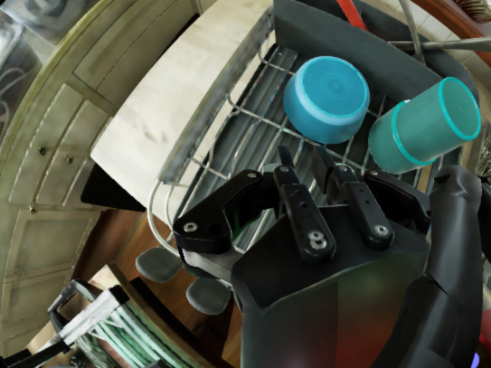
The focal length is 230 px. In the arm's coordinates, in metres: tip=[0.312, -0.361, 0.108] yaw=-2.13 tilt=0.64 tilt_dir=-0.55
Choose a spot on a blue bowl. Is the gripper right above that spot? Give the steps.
Blue bowl: at (340, 97)
Where the gripper would land: (280, 177)
Gap right in the image ≈ 0.067 m
Gap up in the image ≈ 0.084 m
Image right, in the arm's axes = (cos(yaw), sin(yaw)) = (cos(-2.13), sin(-2.13)) = (-0.531, -0.848)
Image up, in the arm's axes = (-sin(yaw), cos(yaw)) = (0.848, -0.531)
Move = gap right · image right + gap up · image up = 0.067 · (-0.531, -0.848) + 0.084 · (0.848, -0.531) = (0.036, -0.101) m
Goal = tip + move = (0.312, -0.361) + (0.036, -0.101) = (0.348, -0.462) m
Distance to move = √(0.036² + (-0.101)²) = 0.107 m
Lined up (within 0.02 m)? 0.107 ≥ 0.02, so no
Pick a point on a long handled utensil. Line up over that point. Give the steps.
Long handled utensil: at (484, 47)
Where the gripper would land: (280, 177)
Gap right in the image ≈ 0.229 m
Gap up in the image ≈ 0.114 m
Image right, in the arm's axes = (cos(yaw), sin(yaw)) = (cos(-2.13), sin(-2.13)) = (-0.531, -0.848)
Image up, in the arm's axes = (-sin(yaw), cos(yaw)) = (0.848, -0.531)
Move = gap right · image right + gap up · image up = 0.229 · (-0.531, -0.848) + 0.114 · (0.848, -0.531) = (-0.025, -0.255) m
Goal = tip + move = (0.312, -0.361) + (-0.025, -0.255) = (0.287, -0.616) m
Distance to move = √((-0.025)² + (-0.255)²) = 0.256 m
Lined up before moving (within 0.02 m)? 0.256 ≥ 0.02, so no
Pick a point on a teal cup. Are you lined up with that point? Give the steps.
Teal cup: at (428, 135)
Where the gripper would land: (280, 177)
Gap right in the image ≈ 0.135 m
Gap up in the image ≈ 0.021 m
Image right, in the arm's axes = (cos(yaw), sin(yaw)) = (cos(-2.13), sin(-2.13)) = (-0.531, -0.848)
Image up, in the arm's axes = (-sin(yaw), cos(yaw)) = (0.848, -0.531)
Move = gap right · image right + gap up · image up = 0.135 · (-0.531, -0.848) + 0.021 · (0.848, -0.531) = (-0.054, -0.126) m
Goal = tip + move = (0.312, -0.361) + (-0.054, -0.126) = (0.258, -0.487) m
Distance to move = √((-0.054)² + (-0.126)²) = 0.137 m
Lined up (within 0.02 m)? 0.137 ≥ 0.02, so no
